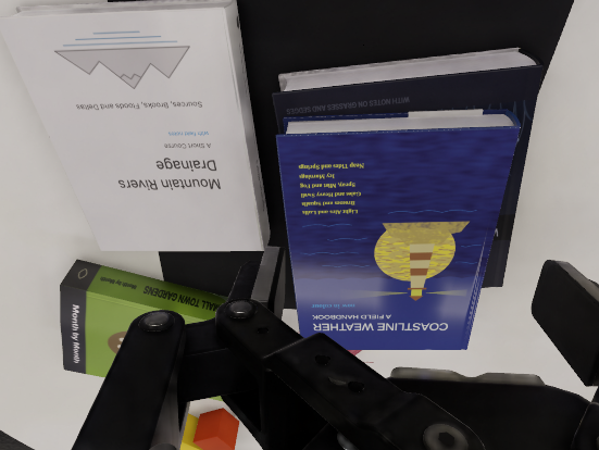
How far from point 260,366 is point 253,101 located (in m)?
0.360

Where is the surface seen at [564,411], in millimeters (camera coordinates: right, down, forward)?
(49, 35, 82)

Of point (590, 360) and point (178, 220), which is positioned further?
point (178, 220)

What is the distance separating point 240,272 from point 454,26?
1.062 feet

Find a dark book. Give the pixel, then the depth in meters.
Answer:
[335,88], 0.358 meters

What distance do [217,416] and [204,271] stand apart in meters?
0.322

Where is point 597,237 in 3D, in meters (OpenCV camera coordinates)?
(0.331, 0.014, 0.490)

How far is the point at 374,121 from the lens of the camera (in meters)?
0.363

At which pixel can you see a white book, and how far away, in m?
(144, 184), 0.438 m

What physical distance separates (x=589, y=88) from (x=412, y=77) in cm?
17.3

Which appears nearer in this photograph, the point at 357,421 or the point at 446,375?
the point at 357,421

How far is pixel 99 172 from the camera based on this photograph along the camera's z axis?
1.426 ft

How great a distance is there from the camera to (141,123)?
398mm

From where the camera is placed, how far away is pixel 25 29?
0.359m

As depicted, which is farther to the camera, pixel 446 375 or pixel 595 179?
pixel 595 179

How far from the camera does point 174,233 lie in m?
0.473

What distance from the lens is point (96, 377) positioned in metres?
0.727

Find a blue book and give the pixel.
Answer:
(377, 208)

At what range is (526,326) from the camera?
587 mm

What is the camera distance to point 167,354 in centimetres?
9.2

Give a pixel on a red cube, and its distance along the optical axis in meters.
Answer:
(222, 428), 0.736 meters
